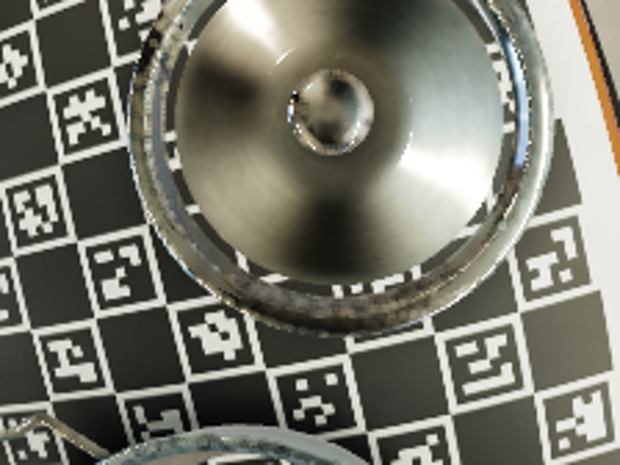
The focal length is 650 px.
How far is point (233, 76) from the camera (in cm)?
15.0
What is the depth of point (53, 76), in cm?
16.3
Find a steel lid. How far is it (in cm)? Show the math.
Pixel: (377, 101)
Endpoints: (175, 120), (503, 120)
Span in pixels = 503 - 175 = 328 px
Real span ≈ 7.6 cm
Depth = focal length × real span / span in pixels = 650 × 7.6 / 328 = 15.1 cm
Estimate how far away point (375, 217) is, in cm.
14.2
